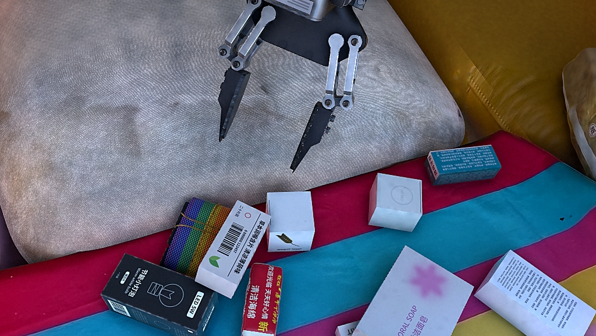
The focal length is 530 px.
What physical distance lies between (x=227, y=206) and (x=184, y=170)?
2.18 inches

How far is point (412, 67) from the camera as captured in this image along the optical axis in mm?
620

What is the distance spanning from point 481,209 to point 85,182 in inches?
15.18

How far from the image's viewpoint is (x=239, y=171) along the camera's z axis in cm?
50.5

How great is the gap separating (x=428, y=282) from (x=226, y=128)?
8.19 inches

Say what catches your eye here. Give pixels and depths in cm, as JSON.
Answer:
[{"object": "black box", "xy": [131, 285], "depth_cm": 42.3}, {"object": "small white box", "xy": [396, 205], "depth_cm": 49.2}, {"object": "white cube box", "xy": [288, 216], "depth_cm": 46.9}, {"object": "red wrapped block", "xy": [259, 296], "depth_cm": 42.7}, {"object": "long white box", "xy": [539, 294], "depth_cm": 45.2}]

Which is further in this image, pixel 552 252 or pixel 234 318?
pixel 552 252

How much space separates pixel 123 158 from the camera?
1.571 feet

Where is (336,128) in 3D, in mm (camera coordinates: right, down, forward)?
(40, -40, 537)

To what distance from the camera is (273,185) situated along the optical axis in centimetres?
51.8

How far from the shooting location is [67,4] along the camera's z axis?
556mm

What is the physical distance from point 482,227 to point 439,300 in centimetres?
13.0

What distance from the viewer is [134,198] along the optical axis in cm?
47.9

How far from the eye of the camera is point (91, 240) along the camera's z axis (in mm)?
479

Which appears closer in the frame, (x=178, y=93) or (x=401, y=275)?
(x=401, y=275)

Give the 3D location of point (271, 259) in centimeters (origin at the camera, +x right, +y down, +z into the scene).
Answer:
(-2.5, 8.4, 48.7)

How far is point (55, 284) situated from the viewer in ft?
1.50
